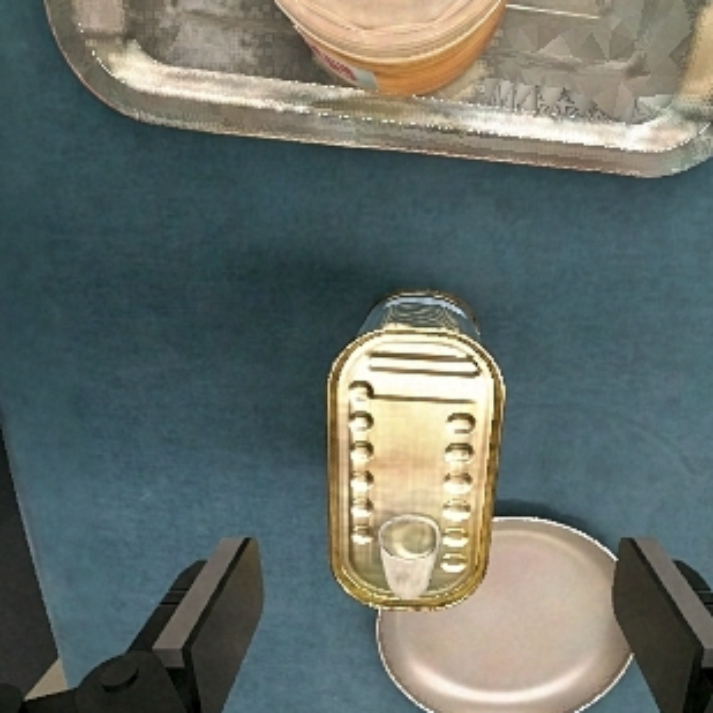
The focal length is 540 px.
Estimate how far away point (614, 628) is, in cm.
29.4
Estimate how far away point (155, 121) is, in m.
0.203
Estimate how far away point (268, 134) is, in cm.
20.4
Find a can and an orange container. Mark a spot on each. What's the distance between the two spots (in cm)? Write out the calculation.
Can: pixel (416, 511), depth ≈ 17.8 cm
Orange container: pixel (398, 86), depth ≈ 19.2 cm
Gap across the image ≈ 14.9 cm
Depth gap = 19.2 − 17.8 = 1.4 cm
Total distance = √(gap across the image² + depth gap²) = √(14.9² + 1.4²) = 15.0 cm
